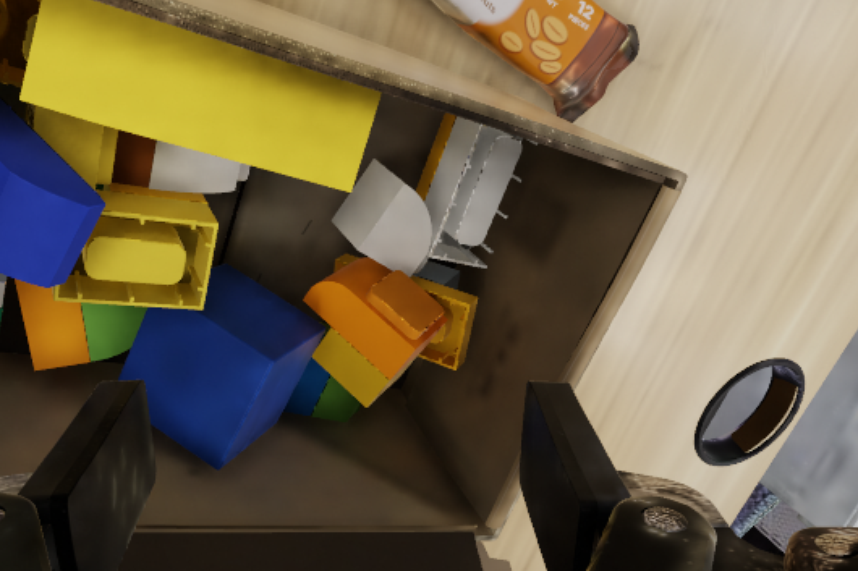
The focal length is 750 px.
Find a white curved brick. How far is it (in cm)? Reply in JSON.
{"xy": [369, 207], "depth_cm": 30.3}
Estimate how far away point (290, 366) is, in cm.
28.4
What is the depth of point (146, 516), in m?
0.248
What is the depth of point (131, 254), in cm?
23.7
